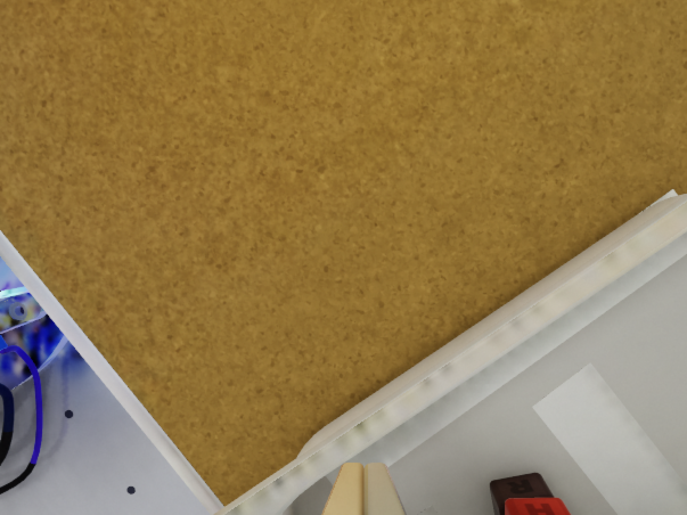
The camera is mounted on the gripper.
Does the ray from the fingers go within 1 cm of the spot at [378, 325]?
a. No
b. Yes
a
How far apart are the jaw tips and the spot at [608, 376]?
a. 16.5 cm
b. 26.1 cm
b
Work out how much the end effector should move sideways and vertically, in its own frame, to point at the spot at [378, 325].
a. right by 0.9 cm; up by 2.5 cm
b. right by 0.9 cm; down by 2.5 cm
b
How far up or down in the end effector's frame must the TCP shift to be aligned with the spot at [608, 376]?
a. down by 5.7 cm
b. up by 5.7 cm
a
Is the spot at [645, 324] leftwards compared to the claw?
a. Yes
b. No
b
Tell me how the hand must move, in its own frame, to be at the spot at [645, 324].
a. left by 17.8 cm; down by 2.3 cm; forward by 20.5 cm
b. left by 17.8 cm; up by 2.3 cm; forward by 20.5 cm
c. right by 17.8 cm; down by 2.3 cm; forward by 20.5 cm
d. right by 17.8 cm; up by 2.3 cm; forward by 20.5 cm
c
